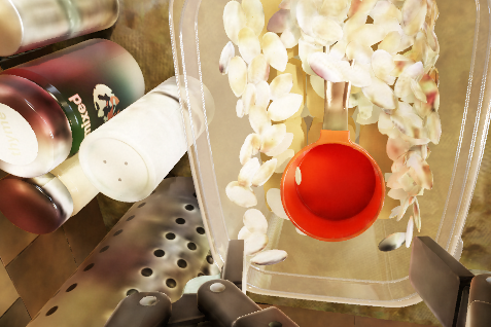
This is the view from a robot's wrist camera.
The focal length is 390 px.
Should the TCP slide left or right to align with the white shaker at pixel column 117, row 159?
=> left
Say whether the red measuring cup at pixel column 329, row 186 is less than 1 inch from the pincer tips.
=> no
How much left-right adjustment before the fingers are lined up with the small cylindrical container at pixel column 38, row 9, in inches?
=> left: 4.8 inches
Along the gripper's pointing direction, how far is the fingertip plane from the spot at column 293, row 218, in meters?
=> 0.041 meters
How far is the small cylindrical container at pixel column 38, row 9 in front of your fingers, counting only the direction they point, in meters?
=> 0.035 meters
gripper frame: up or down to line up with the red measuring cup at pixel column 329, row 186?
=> up
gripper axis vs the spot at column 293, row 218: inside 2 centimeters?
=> yes
